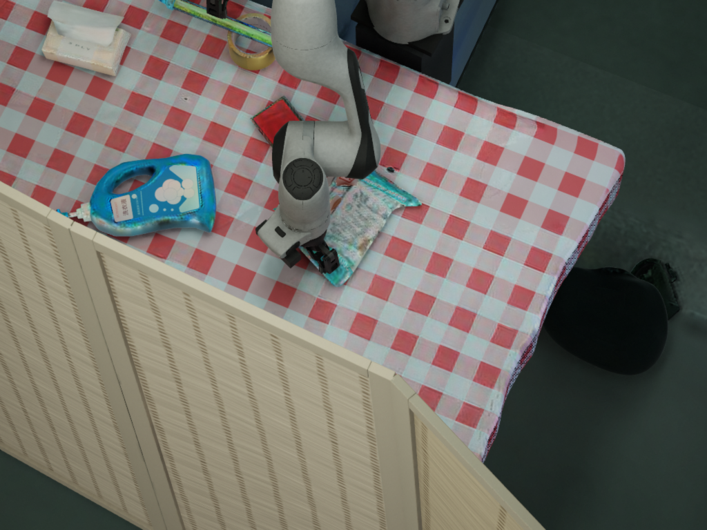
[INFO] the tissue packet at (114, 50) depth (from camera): 4.63 m
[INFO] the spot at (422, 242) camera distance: 4.52 m
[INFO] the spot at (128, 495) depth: 4.86 m
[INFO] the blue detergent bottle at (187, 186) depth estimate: 4.52 m
